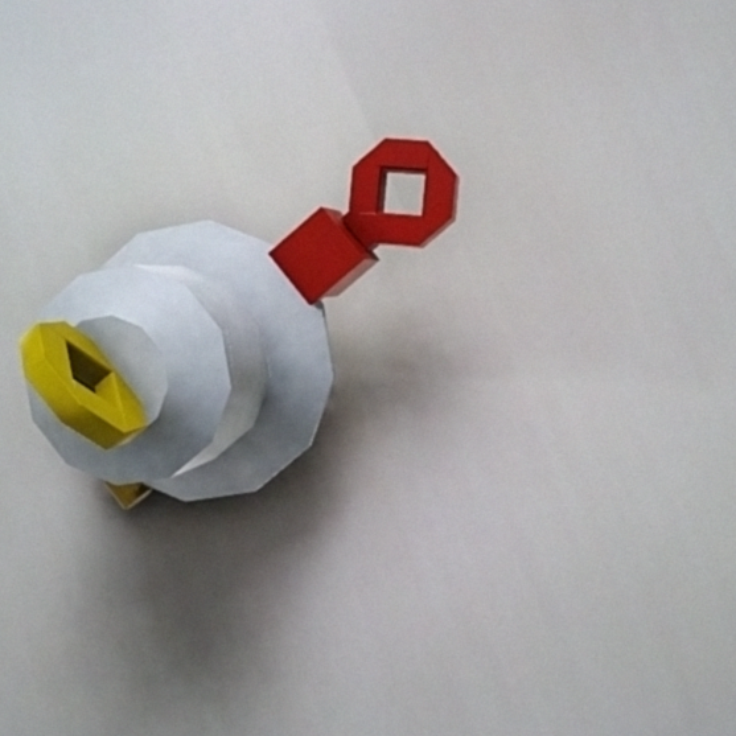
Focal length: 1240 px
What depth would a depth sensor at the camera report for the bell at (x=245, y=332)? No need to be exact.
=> about 30 cm
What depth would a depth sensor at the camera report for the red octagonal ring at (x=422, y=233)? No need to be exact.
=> about 33 cm
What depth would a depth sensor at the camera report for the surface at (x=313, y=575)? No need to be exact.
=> about 35 cm
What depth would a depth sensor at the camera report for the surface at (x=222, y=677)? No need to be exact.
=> about 34 cm
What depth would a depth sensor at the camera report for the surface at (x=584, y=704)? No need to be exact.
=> about 36 cm
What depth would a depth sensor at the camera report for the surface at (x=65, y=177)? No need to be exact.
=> about 37 cm
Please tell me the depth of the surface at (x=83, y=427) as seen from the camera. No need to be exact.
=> about 26 cm
